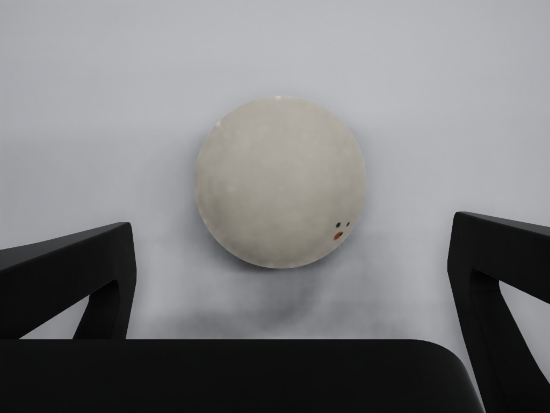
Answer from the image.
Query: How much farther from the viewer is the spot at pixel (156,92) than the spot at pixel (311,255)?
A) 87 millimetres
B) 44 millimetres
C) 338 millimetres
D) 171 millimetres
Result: B
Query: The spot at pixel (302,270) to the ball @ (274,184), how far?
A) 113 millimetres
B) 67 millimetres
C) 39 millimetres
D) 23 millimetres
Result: C
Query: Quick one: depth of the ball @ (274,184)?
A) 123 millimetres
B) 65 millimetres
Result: A
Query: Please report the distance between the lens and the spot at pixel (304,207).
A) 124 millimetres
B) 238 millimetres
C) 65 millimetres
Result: A
